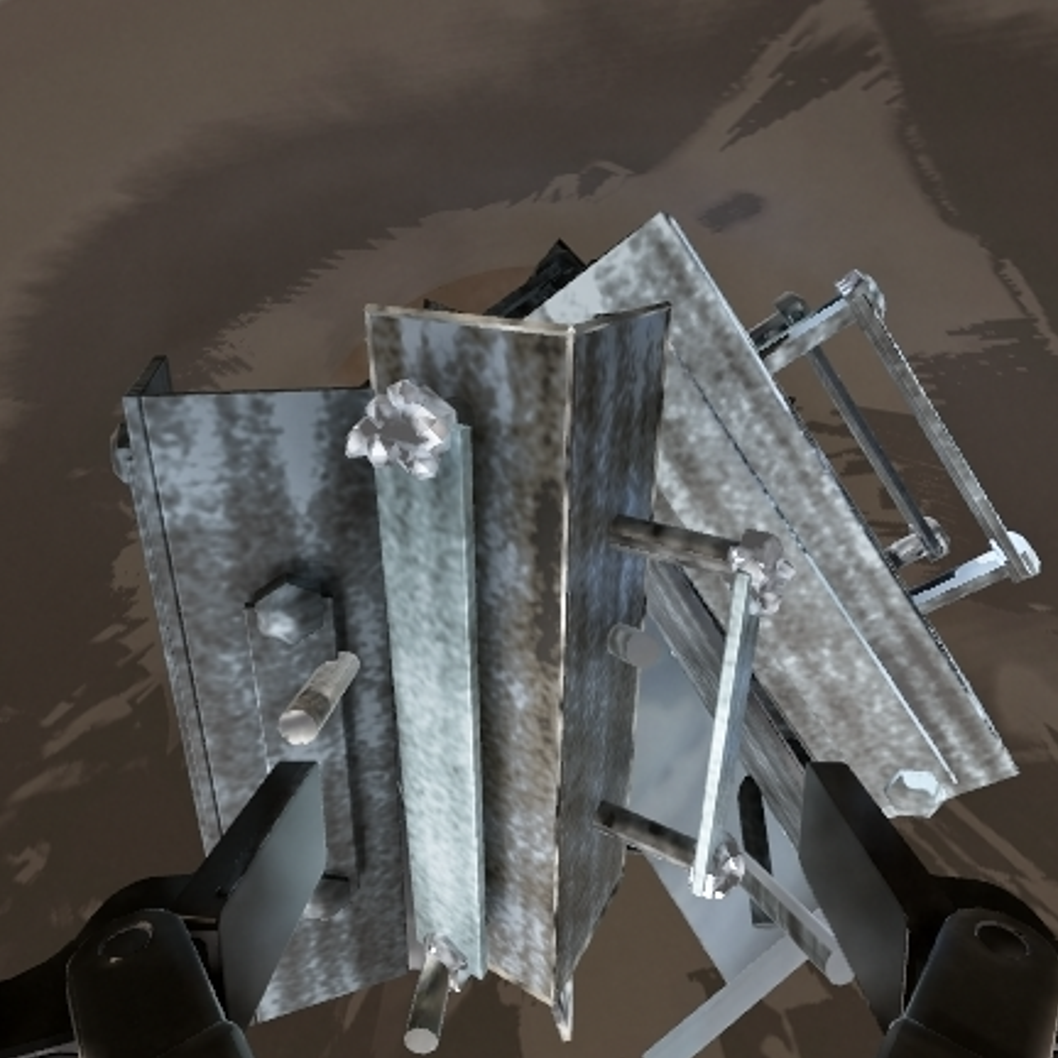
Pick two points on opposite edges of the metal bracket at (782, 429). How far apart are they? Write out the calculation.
Actual size ~ 17.5 cm
Edges: (649, 223), (1008, 778)
Apparent size = sqrt((1008 - 649)**2 + (778 - 223)**2) = 661 px
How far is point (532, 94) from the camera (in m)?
0.122
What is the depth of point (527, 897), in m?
0.176
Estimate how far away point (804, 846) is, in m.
0.124
